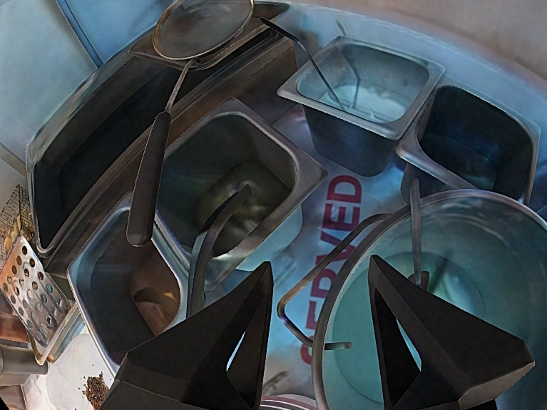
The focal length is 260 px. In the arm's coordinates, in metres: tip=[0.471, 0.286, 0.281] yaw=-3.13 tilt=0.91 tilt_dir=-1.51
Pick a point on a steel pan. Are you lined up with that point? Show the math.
Steel pan: pixel (365, 90)
Going straight down, the gripper lands at: (328, 296)
Error right in the picture ≈ 0.070 m
Error up in the picture ≈ 0.293 m
Picture right, in the arm's axes = (cos(yaw), sin(yaw)) = (cos(-3.13), sin(-3.13)) = (-1.000, -0.012)
Picture up, in the arm's axes = (-sin(yaw), cos(yaw)) = (0.012, -1.000)
Move = error right × picture right + error up × picture up = 0.070 × (-1.000, -0.012) + 0.293 × (0.012, -1.000) = (-0.066, -0.294) m
Target = tip + move = (0.471, 0.286) + (-0.066, -0.294) = (0.405, -0.008) m
Length of the move = √((-0.066)² + (-0.294)²) = 0.301 m
Lined up (within 0.02 m)? 0.301 ≥ 0.02, so no
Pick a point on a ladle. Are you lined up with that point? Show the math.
Ladle: pixel (417, 264)
Going straight down, the gripper lands at: (328, 296)
Error right in the picture ≈ 0.074 m
Error up in the picture ≈ 0.012 m
Picture right, in the arm's axes = (cos(yaw), sin(yaw)) = (cos(-3.13), sin(-3.13)) = (-1.000, -0.012)
Picture up, in the arm's axes = (-sin(yaw), cos(yaw)) = (0.012, -1.000)
Move = error right × picture right + error up × picture up = 0.074 × (-1.000, -0.012) + 0.012 × (0.012, -1.000) = (-0.074, -0.013) m
Target = tip + move = (0.471, 0.286) + (-0.074, -0.013) = (0.397, 0.273) m
Length of the move = √((-0.074)² + (-0.013)²) = 0.075 m
Lined up (within 0.02 m)? 0.075 ≥ 0.02, so no
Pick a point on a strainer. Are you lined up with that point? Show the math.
Strainer: pixel (200, 28)
Going straight down, the gripper lands at: (328, 296)
Error right in the picture ≈ -0.199 m
Error up in the picture ≈ 0.390 m
Picture right, in the arm's axes = (cos(yaw), sin(yaw)) = (cos(-3.13), sin(-3.13)) = (-1.000, -0.012)
Picture up, in the arm's axes = (-sin(yaw), cos(yaw)) = (0.012, -1.000)
Move = error right × picture right + error up × picture up = -0.199 × (-1.000, -0.012) + 0.390 × (0.012, -1.000) = (0.204, -0.388) m
Target = tip + move = (0.471, 0.286) + (0.204, -0.388) = (0.675, -0.102) m
Length of the move = √(0.204² + (-0.388)²) = 0.438 m
Lined up (within 0.02 m)? 0.438 ≥ 0.02, so no
